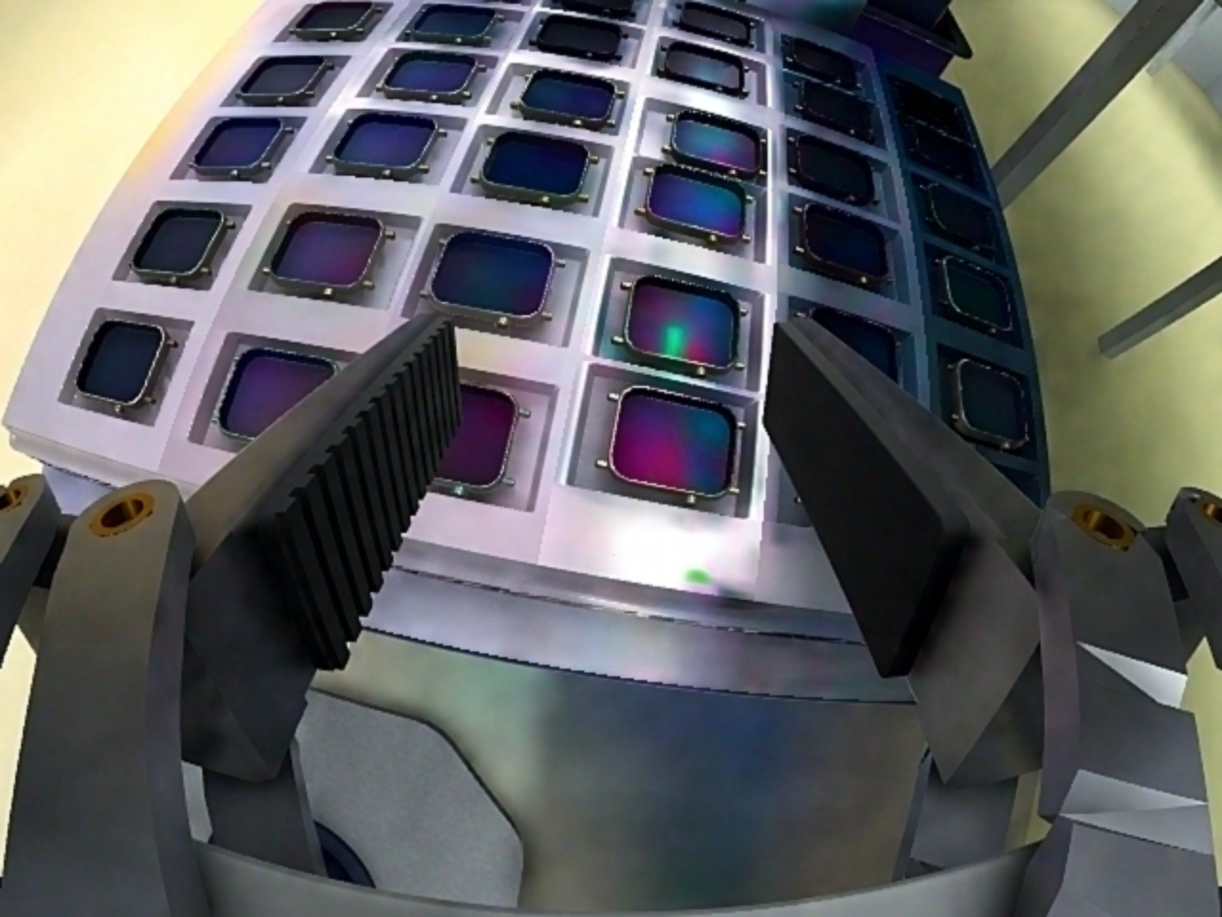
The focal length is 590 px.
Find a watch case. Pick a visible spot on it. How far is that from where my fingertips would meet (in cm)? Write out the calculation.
Where the fingertips would meet: pixel (613, 361), depth: about 10.8 cm
Watch case: pixel (684, 438), depth: about 21.8 cm
Ahead = object depth - fingertip depth = 21.8 - 10.8 = 11.0 cm
Right of the fingertips: about 2.7 cm
Down from the fingertips: about 1.1 cm
Distance = sqrt(ahead^2 + right^2 + down^2) = sqrt(11.0^2 + 2.7^2 + 1.1^2) = 11.4 cm
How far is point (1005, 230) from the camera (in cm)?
28.7
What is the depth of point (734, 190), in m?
0.257
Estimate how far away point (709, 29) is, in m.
0.295
